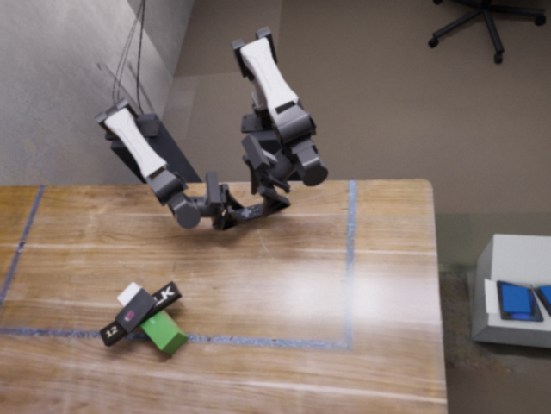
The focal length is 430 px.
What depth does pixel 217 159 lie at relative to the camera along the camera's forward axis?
2.462 meters

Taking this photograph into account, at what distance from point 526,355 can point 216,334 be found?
1.334 m

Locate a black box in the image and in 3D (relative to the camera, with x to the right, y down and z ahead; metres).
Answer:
(164, 297), at (-0.282, 0.229, 1.090)

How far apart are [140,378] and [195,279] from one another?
28.6cm

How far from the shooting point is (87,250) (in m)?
1.312

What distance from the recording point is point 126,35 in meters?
2.327

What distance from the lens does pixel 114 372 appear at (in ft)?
3.687

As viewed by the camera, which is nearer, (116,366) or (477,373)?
(116,366)

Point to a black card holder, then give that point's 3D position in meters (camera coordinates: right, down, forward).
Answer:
(137, 307), at (-0.349, 0.254, 1.082)

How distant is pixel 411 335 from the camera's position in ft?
3.354

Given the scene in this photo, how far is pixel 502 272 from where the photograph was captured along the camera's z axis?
1.593 m

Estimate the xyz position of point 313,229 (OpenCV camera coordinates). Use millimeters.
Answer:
(107, 64, 1196)

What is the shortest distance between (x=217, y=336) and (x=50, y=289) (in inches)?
21.75

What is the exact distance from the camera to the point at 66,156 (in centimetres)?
188.3

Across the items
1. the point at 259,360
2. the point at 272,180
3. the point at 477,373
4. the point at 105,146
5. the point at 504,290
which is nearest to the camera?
the point at 272,180

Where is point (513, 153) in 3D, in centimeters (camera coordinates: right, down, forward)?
(118.0, -26.2, 212.0)

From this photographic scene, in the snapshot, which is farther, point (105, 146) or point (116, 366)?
point (105, 146)

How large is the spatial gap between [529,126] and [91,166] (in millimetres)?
2183

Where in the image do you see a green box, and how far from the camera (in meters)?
(171,334), 1.062 meters

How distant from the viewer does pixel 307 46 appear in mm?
2726
